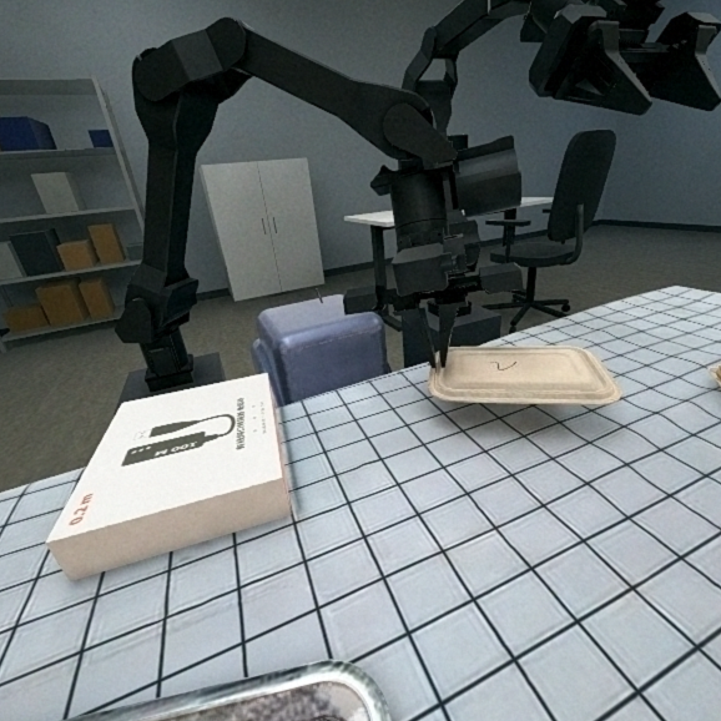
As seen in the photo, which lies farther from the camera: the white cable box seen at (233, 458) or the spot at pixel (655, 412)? spot at pixel (655, 412)
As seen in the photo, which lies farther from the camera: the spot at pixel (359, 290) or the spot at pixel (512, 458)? spot at pixel (359, 290)
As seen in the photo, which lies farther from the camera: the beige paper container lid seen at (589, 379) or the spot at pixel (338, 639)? beige paper container lid seen at (589, 379)
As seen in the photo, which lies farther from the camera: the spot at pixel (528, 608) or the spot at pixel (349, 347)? spot at pixel (349, 347)
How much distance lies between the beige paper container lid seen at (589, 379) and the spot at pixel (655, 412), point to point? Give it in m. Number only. 0.10
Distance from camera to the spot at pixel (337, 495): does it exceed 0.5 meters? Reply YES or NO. NO
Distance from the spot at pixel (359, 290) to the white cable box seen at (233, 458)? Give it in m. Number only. 0.21
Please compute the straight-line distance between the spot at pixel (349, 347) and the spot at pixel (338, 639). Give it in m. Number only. 0.48
